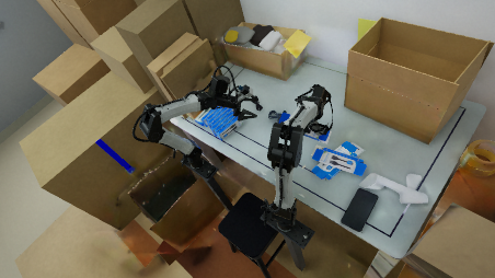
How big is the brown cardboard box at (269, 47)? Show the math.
Physical span: about 49.6 cm
Edge pixels: (223, 35), (306, 58)
Span in pixels = sqrt((306 - 223)^2 + (58 - 35)^2) = 86 px
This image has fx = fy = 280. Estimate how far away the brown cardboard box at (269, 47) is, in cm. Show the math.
Depth = focal length * physical span / span in pixels = 280 * 49.6 / 86 = 161.5 cm
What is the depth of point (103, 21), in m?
2.153
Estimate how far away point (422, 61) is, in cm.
119.1
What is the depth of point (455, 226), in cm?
85.1
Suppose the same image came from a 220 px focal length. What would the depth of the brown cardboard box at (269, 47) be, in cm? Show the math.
Depth = focal length * physical span / span in pixels = 220 * 49.6 / 86 = 126.9 cm
